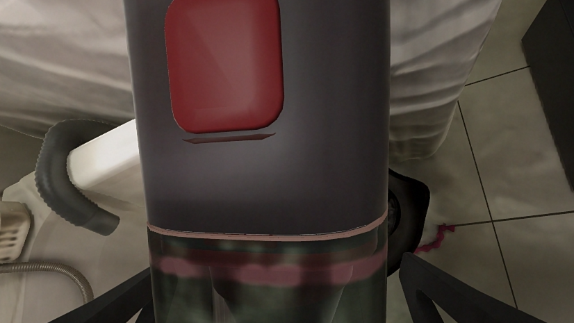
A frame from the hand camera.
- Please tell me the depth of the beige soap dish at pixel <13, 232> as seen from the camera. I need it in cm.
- 33.2 centimeters
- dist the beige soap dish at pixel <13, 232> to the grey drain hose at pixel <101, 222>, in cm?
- 12.0 centimeters
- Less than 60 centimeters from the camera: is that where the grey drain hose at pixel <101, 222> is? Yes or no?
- yes
